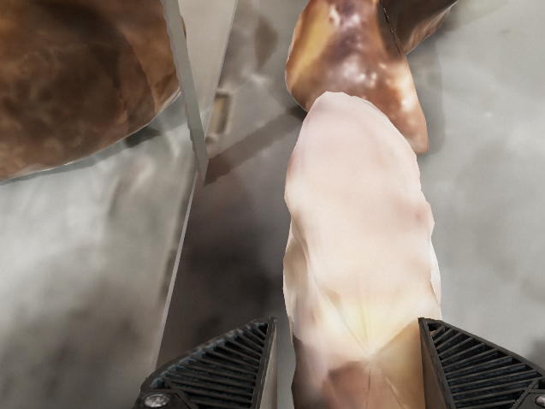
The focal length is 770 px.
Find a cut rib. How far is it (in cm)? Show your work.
Pixel: (373, 254)
Edges: (283, 292), (441, 292)
Size in pixels = 441 - 283 = 158 px
Real size ≈ 4.0 cm
Distance = focal length * real size / size in pixels = 770 * 4.0 / 158 = 19.5 cm
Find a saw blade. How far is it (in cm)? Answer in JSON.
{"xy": [175, 20], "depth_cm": 26.0}
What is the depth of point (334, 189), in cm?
20.6
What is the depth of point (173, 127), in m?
0.339
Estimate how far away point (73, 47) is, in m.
0.290
